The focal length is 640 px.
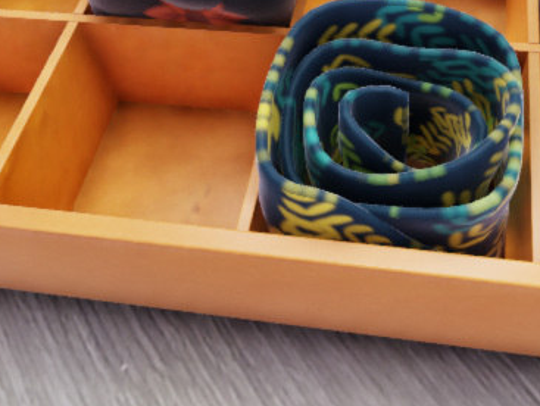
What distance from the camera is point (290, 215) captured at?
179 millimetres

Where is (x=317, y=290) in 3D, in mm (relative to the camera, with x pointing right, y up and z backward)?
(14, -25, -188)

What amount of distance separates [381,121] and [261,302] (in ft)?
0.227

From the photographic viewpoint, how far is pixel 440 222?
0.547 feet

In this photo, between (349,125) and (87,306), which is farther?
(87,306)

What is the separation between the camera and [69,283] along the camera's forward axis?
0.223m

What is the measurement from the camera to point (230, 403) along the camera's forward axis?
0.210 m

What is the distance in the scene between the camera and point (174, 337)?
224 millimetres

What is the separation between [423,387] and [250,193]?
8.3 cm

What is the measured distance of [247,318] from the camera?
0.220 metres

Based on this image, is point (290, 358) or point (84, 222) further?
point (290, 358)

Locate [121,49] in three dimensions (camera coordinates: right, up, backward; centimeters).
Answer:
(-5.6, 5.8, -24.7)

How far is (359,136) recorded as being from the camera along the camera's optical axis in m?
0.182

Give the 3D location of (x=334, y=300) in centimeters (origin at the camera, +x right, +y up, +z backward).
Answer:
(1.9, -2.9, -19.3)

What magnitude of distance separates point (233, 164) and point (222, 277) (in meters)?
0.069

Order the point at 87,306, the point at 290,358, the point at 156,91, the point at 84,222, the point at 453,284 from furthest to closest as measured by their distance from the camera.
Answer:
the point at 156,91 > the point at 87,306 > the point at 290,358 > the point at 84,222 > the point at 453,284

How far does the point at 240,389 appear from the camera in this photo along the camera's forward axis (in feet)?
0.694

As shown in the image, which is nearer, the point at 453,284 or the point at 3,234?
the point at 453,284

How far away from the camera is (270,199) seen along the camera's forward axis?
7.11 inches

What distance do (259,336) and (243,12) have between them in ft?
0.357

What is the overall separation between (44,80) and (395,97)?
0.119 meters

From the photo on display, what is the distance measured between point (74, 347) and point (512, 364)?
146mm

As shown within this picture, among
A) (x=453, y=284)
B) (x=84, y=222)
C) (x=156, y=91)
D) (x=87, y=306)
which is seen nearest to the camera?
(x=453, y=284)
